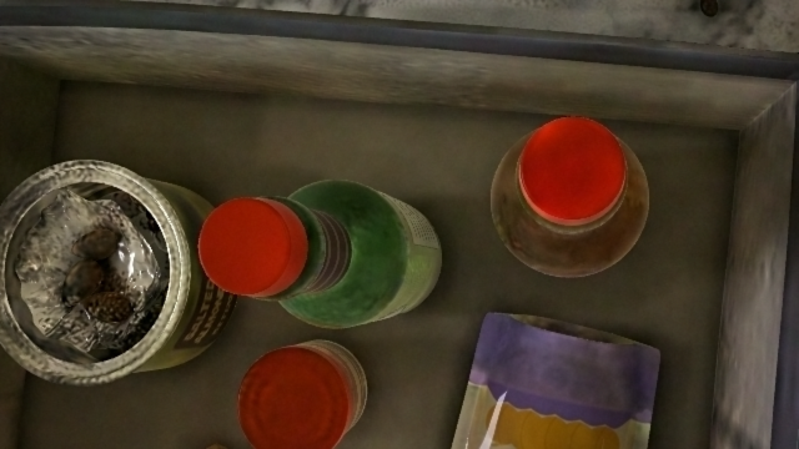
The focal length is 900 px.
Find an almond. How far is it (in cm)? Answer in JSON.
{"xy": [81, 273], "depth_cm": 36.1}
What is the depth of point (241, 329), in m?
0.394
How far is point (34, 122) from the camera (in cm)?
40.0
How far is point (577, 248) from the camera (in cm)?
26.6
